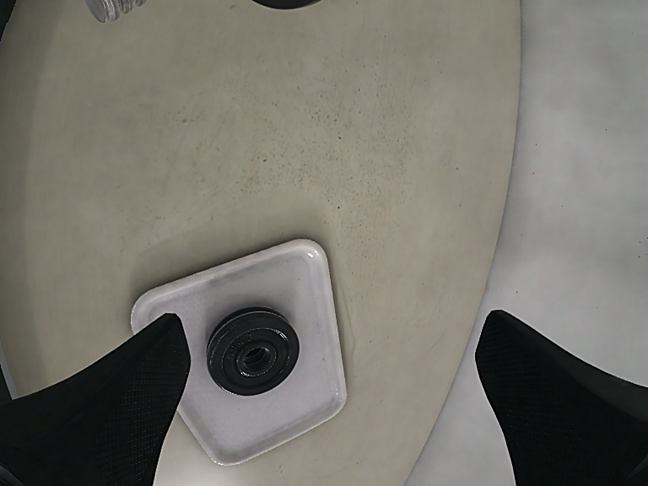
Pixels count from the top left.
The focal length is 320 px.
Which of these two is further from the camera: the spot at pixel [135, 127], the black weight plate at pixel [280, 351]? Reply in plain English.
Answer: In this photo, of the spot at pixel [135, 127] and the black weight plate at pixel [280, 351], the more distant one is the black weight plate at pixel [280, 351].
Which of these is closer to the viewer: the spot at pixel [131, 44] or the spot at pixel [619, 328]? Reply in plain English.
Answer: In this photo, of the spot at pixel [131, 44] and the spot at pixel [619, 328], the one closer to the camera is the spot at pixel [131, 44].
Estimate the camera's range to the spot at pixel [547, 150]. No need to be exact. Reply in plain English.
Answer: Measured from the camera, the spot at pixel [547, 150] is 17 in away.
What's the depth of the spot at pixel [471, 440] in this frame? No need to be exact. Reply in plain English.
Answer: The camera depth at the spot at pixel [471, 440] is 21 in.
